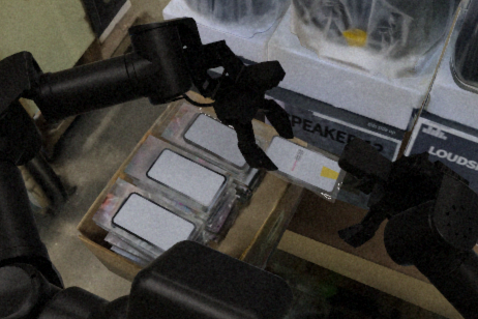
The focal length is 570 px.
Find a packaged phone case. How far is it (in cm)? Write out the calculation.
Location: (157, 215)
Opposite edges: (135, 243), (158, 198)
Apparent size = √((158 - 135)² + (243 - 198)²) = 51 px
Actual size ≈ 9.9 cm
Depth = focal length · actual size / apparent size = 570 · 9.9 / 51 = 110.6 cm
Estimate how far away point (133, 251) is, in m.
1.168
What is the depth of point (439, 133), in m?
1.062
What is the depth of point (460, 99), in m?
0.988
